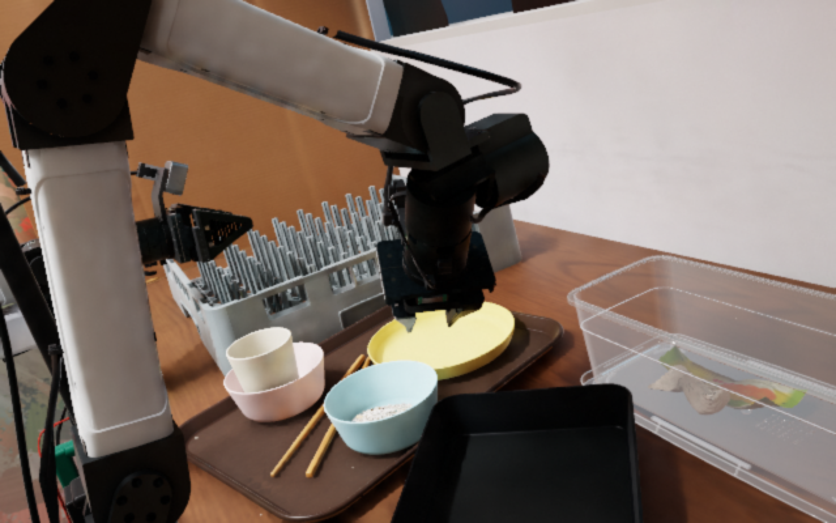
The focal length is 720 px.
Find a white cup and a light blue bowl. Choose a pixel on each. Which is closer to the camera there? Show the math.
White cup: pixel (272, 366), depth ≈ 78.8 cm
Light blue bowl: pixel (372, 438), depth ≈ 68.7 cm
Depths: 68.7 < 78.8
Closer: light blue bowl
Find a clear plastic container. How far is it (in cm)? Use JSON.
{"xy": [796, 500], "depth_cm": 52.2}
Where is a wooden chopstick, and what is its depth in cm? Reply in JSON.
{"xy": [319, 412], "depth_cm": 80.0}
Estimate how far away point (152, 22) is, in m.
0.428
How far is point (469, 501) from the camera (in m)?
0.612
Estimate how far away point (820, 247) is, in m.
0.826
